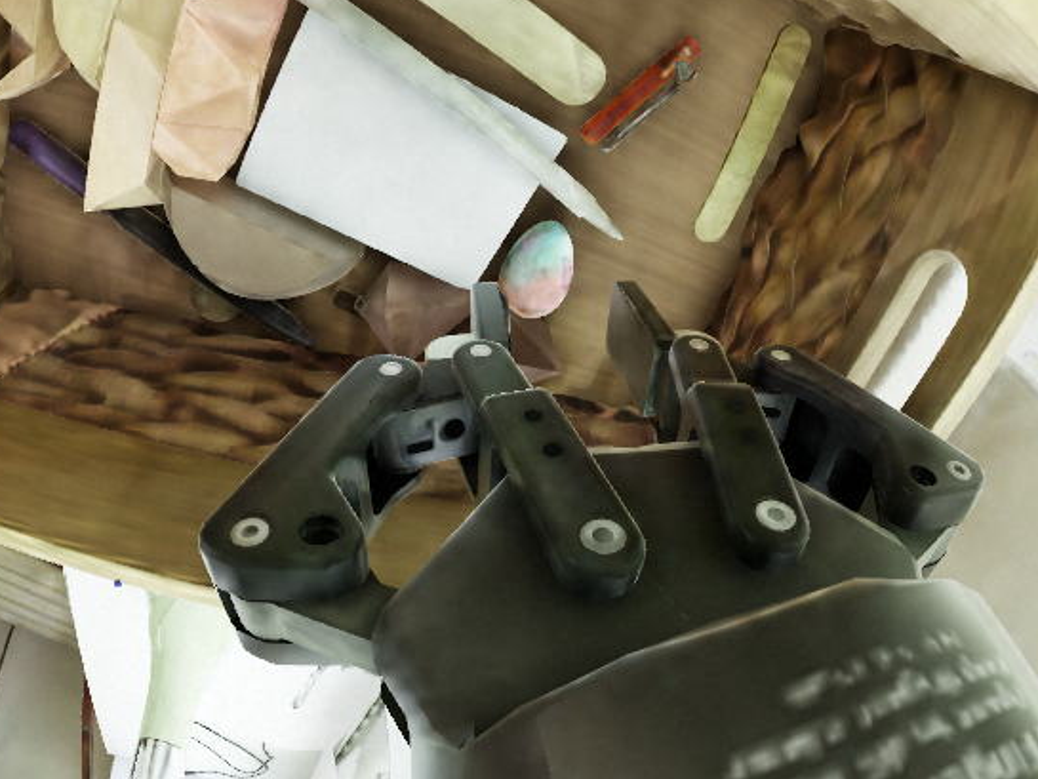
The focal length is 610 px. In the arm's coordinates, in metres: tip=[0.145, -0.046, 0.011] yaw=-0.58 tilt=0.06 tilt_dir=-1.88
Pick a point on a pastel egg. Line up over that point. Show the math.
Pastel egg: pixel (532, 279)
Spot straight below the gripper: (535, 270)
Error right in the image: about -0.001 m
Error up in the image: about -0.003 m
Image right, in the arm's axes = (cos(yaw), sin(yaw)) = (cos(-0.58), sin(-0.58)) = (0.836, -0.548)
Image up, in the arm's axes = (-sin(yaw), cos(yaw)) = (0.548, 0.836)
Move = error right * image right + error up * image up = -0.001 * (0.836, -0.548) + (-0.003) * (0.548, 0.836) = (-0.002, -0.002) m
Target = tip + move = (0.145, -0.046) + (-0.002, -0.002) = (0.143, -0.048) m
Length of the move = sqrt((-0.002)^2 + (-0.002)^2) = 0.003 m
Lined up to begin with (within 0.02 m)? 0.003 < 0.02, so yes
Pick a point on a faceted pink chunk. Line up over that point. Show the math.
Faceted pink chunk: pixel (248, 18)
Spot straight below the gripper: (535, 270)
Error right in the image: about -0.084 m
Error up in the image: about 0.083 m
Image right, in the arm's axes = (cos(yaw), sin(yaw)) = (cos(-0.58), sin(-0.58)) = (0.836, -0.548)
Image up, in the arm's axes = (-sin(yaw), cos(yaw)) = (0.548, 0.836)
Move = error right * image right + error up * image up = -0.084 * (0.836, -0.548) + 0.083 * (0.548, 0.836) = (-0.025, 0.115) m
Target = tip + move = (0.145, -0.046) + (-0.025, 0.115) = (0.120, 0.069) m
Length of the move = sqrt((-0.025)^2 + 0.115^2) = 0.118 m
Lined up to begin with (within 0.02 m)? 0.118 >= 0.02, so no
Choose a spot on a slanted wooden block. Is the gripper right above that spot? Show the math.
Slanted wooden block: pixel (126, 124)
Spot straight below the gripper: (535, 270)
Error right in the image: about -0.123 m
Error up in the image: about 0.057 m
Image right, in the arm's axes = (cos(yaw), sin(yaw)) = (cos(-0.58), sin(-0.58)) = (0.836, -0.548)
Image up, in the arm's axes = (-sin(yaw), cos(yaw)) = (0.548, 0.836)
Move = error right * image right + error up * image up = -0.123 * (0.836, -0.548) + 0.057 * (0.548, 0.836) = (-0.072, 0.115) m
Target = tip + move = (0.145, -0.046) + (-0.072, 0.115) = (0.073, 0.069) m
Length of the move = sqrt((-0.072)^2 + 0.115^2) = 0.136 m
Lined up (within 0.02 m)? 0.136 >= 0.02, so no
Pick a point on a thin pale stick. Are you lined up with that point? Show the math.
Thin pale stick: pixel (511, 147)
Spot straight below the gripper: (535, 270)
Error right in the image: about -0.009 m
Error up in the image: about 0.042 m
Image right, in the arm's axes = (cos(yaw), sin(yaw)) = (cos(-0.58), sin(-0.58)) = (0.836, -0.548)
Image up, in the arm's axes = (-sin(yaw), cos(yaw)) = (0.548, 0.836)
Move = error right * image right + error up * image up = -0.009 * (0.836, -0.548) + 0.042 * (0.548, 0.836) = (0.015, 0.040) m
Target = tip + move = (0.145, -0.046) + (0.015, 0.040) = (0.160, -0.006) m
Length of the move = sqrt(0.015^2 + 0.040^2) = 0.043 m
Lined up (within 0.02 m)? 0.043 >= 0.02, so no
